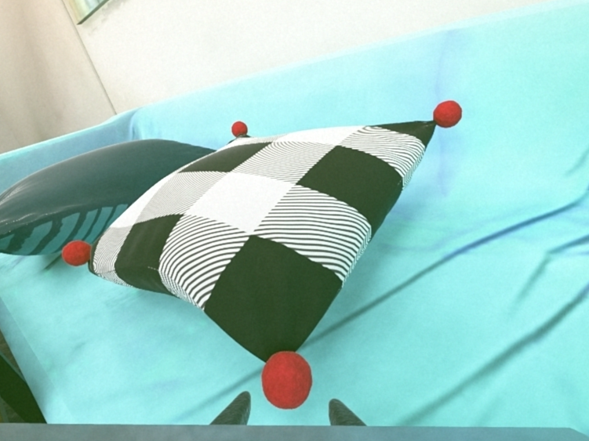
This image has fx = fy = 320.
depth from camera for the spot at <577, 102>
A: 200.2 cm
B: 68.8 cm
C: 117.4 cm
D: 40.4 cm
D
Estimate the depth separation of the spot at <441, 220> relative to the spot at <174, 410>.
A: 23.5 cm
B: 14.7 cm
B
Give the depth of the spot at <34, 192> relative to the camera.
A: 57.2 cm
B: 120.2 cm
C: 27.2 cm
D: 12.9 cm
A
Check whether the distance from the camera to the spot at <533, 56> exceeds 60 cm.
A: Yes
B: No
B
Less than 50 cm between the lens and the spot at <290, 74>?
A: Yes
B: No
B
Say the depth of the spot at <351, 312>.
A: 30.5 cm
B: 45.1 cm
A
